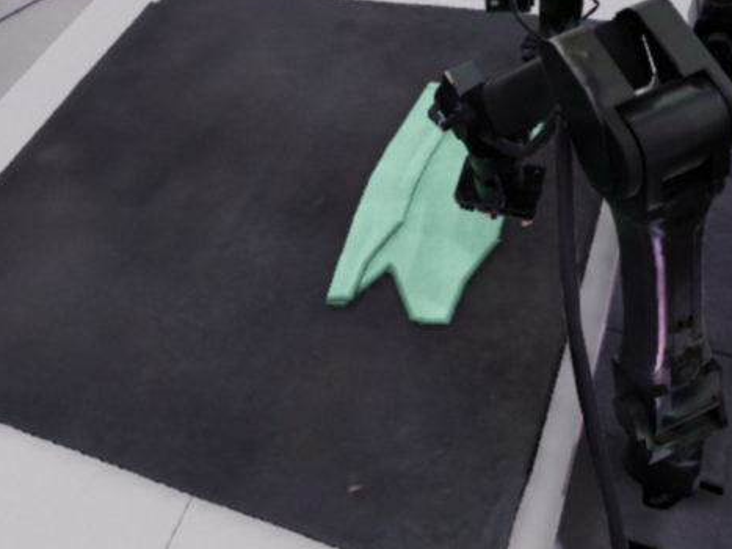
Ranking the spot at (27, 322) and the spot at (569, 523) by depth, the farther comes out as the spot at (27, 322).
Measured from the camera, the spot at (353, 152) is 112.3 centimetres away.
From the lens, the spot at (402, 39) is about 127.8 centimetres away.
